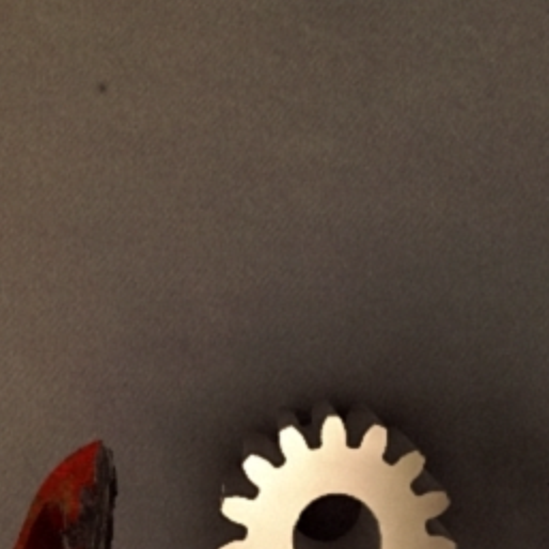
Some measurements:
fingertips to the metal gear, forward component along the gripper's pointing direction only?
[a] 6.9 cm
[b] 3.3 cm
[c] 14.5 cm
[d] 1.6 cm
d

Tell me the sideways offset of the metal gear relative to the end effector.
0.8 cm to the right

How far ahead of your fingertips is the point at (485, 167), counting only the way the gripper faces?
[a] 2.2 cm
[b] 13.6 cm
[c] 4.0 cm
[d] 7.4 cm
d

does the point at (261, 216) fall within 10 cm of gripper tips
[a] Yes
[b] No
a

